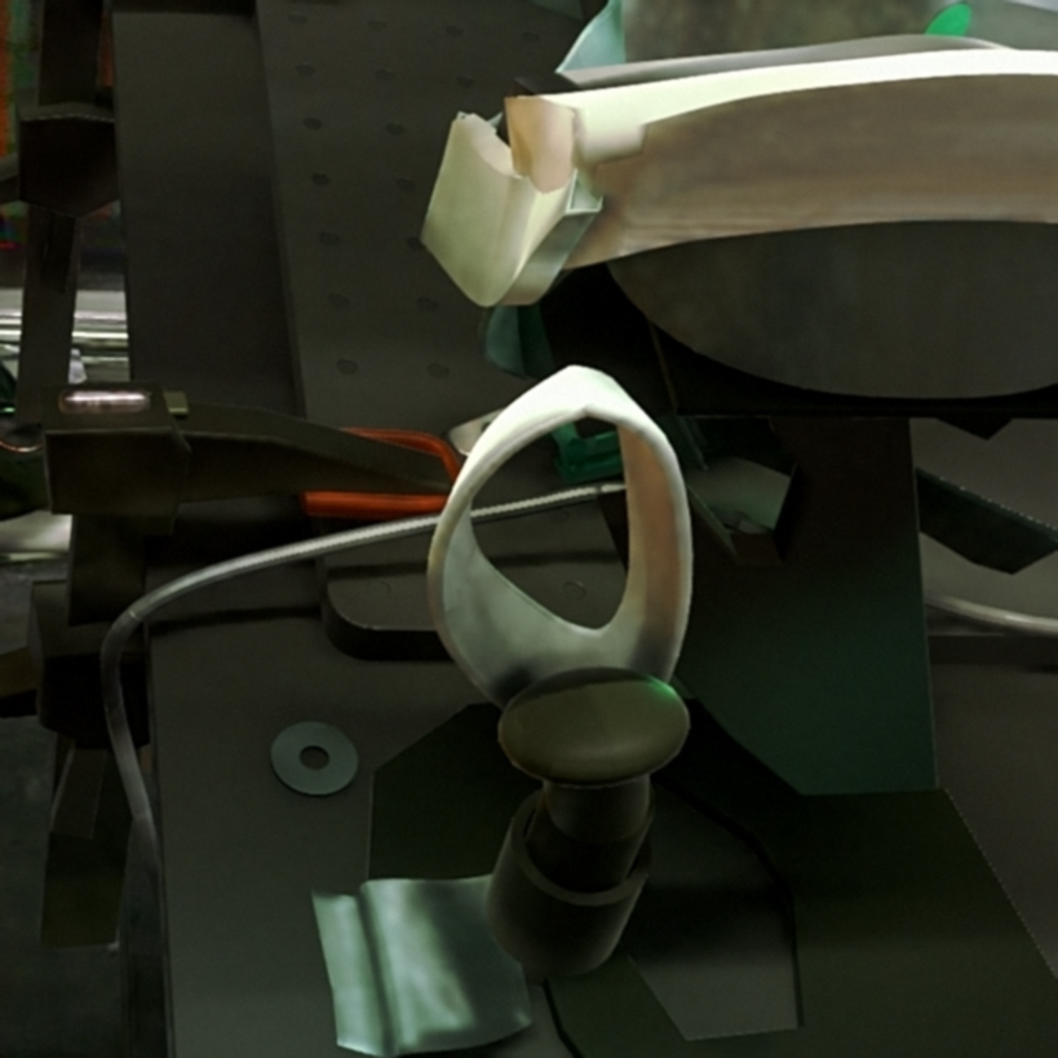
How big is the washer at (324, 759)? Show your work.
Real size ≈ 2.1 cm
Opposite edges: (270, 759), (357, 759)
Size in the image = 357 - 270 = 87 px
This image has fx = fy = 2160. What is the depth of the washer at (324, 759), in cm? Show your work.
Distance = focal length · real size / size in the image = 2160 · 2.1 / 87 = 52.1 cm
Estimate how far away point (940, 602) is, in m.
0.569
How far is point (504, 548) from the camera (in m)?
0.559
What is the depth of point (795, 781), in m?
0.532
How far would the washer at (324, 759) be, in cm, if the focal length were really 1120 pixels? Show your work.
Distance = focal length · real size / size in the image = 1120 · 2.1 / 87 = 27.0 cm
